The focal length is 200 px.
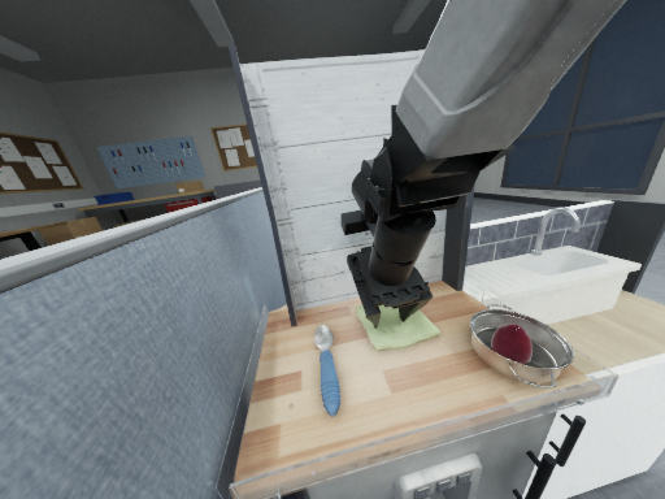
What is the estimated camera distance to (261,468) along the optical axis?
0.196m

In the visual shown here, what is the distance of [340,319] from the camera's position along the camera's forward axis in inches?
14.91

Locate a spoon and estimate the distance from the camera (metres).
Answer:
[326,356], 0.286 metres

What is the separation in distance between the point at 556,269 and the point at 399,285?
0.535 meters

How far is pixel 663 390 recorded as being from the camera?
0.381 m

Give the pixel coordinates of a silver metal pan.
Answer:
(537,371)

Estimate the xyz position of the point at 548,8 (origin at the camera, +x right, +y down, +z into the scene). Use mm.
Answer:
(76, -84, 71)

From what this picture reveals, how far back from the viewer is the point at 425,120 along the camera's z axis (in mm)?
115

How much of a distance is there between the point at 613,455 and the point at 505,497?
1.207ft

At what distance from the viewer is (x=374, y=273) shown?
10.65 inches

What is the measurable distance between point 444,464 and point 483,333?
179mm

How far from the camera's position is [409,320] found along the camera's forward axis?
0.341 metres

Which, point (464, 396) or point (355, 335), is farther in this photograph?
point (355, 335)

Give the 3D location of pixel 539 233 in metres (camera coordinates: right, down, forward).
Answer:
(0.496, -0.039, 0.482)

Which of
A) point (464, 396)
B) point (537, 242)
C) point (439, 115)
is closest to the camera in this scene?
point (439, 115)

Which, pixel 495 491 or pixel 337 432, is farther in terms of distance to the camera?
pixel 495 491

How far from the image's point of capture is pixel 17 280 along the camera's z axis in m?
0.100

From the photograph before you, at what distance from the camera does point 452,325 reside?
32.9 cm

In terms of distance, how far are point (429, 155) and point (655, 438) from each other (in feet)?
2.944
